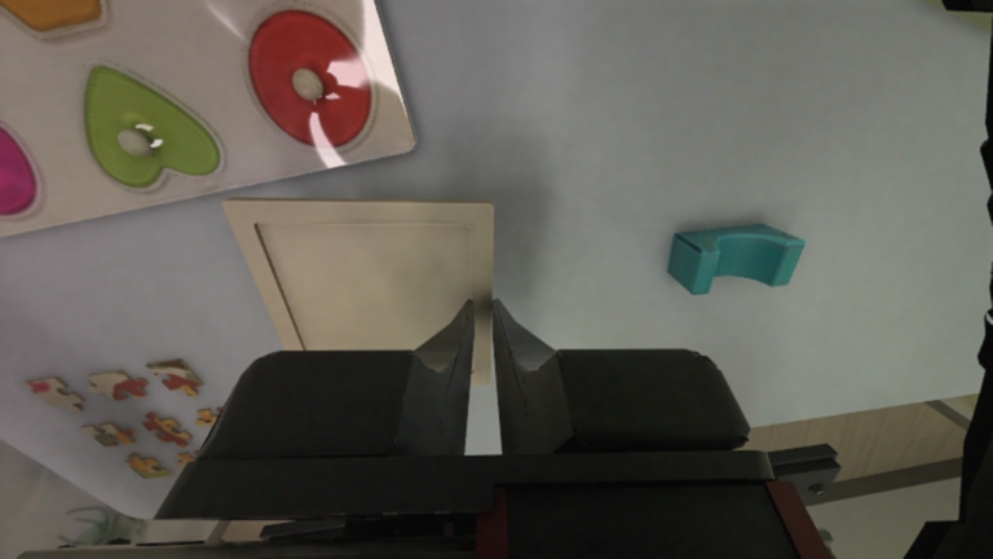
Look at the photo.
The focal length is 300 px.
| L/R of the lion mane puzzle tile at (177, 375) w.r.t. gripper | left |
